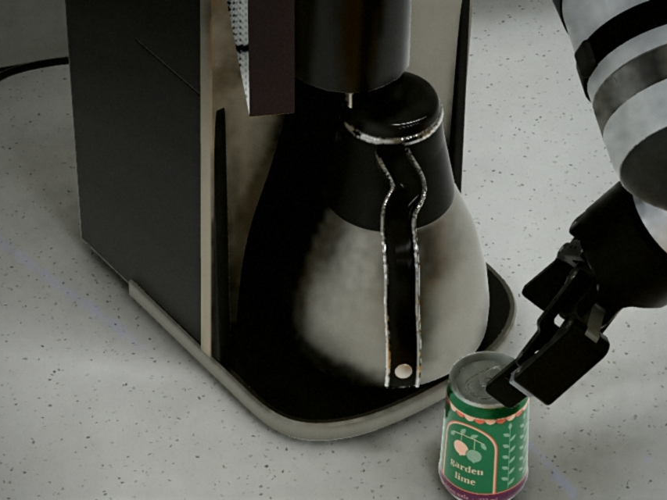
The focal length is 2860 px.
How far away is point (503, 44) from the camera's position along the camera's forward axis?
87.65 inches

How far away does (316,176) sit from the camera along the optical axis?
6.611ft

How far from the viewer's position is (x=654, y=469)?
1.882m

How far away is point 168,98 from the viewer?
1.829 meters

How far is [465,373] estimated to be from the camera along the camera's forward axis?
1822 millimetres

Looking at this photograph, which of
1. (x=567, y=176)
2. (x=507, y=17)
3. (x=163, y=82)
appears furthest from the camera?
(x=507, y=17)

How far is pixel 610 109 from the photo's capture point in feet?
5.012

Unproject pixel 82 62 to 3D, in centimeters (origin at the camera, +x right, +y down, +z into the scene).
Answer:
(-16.8, -12.5, 191.3)

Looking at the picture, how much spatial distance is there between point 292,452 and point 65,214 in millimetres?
293

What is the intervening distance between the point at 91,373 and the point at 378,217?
24.4 centimetres

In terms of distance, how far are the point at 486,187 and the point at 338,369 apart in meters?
0.256

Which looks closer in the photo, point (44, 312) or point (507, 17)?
point (44, 312)

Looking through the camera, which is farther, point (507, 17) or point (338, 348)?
point (507, 17)

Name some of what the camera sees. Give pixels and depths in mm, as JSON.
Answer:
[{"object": "black power cord", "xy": [29, 66], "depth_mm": 2079}, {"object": "coffee carafe", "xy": [385, 218], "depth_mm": 1786}]

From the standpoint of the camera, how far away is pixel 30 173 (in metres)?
2.106

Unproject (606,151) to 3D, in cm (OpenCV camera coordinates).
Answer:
(20.3, -7.4, 212.9)

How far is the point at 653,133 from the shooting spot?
59.12 inches

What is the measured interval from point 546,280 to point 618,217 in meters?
0.147
